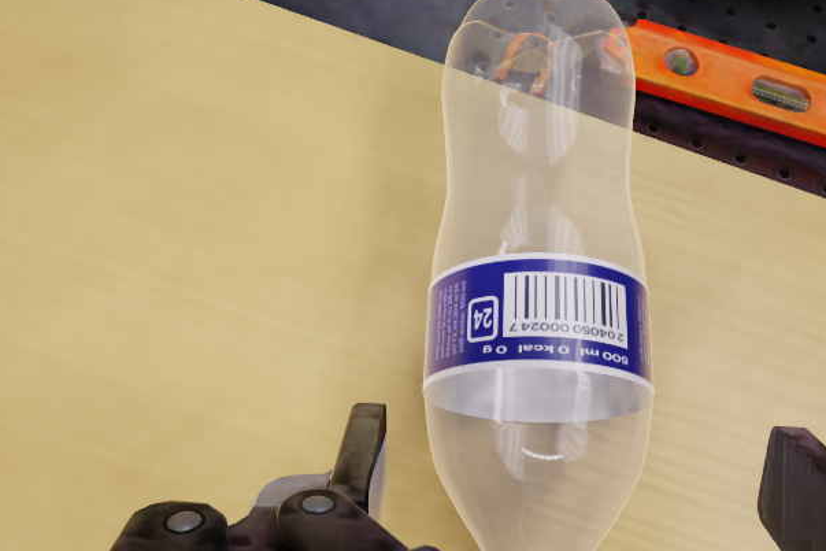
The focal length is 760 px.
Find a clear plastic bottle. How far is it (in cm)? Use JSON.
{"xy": [541, 331], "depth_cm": 19.4}
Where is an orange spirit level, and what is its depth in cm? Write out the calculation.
Position in the image: (670, 58)
Opposite edges: (776, 156), (803, 68)
Size in the image = √((803 - 776)² + (156 - 68)²) = 92 px
True size ≈ 4.8 cm
Distance from the camera = focal length × true size / size in the image = 760 × 4.8 / 92 = 39.7 cm
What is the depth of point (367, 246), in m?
0.270
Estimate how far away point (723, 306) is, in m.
0.273
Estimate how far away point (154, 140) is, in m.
0.278
